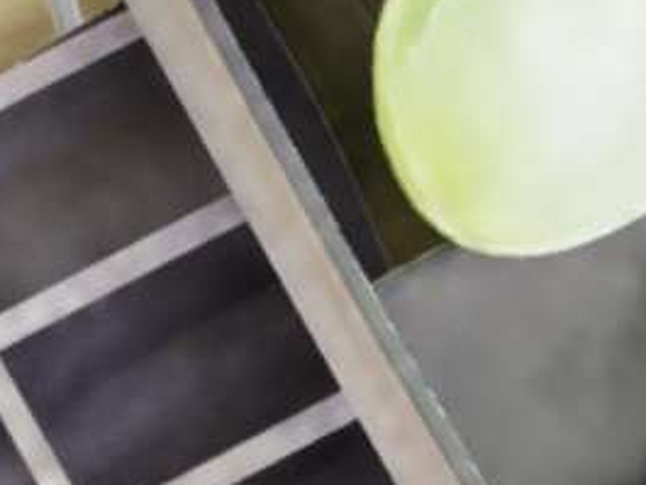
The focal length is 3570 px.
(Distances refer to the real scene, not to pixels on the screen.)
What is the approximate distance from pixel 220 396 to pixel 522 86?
0.387 ft

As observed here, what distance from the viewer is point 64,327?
459mm

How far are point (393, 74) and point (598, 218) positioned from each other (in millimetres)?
24

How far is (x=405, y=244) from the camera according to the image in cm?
40.3

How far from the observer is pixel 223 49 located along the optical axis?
0.341 metres

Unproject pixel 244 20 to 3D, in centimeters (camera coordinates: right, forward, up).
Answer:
(-1.0, 45.5, 2.8)

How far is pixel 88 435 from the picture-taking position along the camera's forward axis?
0.451 meters

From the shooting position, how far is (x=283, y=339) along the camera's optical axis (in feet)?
1.484

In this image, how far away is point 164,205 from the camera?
0.464 m

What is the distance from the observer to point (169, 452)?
17.72 inches

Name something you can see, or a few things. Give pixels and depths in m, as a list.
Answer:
- green spoon [535,79]: 0.343 m

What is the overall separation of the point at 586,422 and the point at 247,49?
0.083 metres

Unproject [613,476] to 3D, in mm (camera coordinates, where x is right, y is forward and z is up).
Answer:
(33, 412, -27)

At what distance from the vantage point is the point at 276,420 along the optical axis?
449 mm
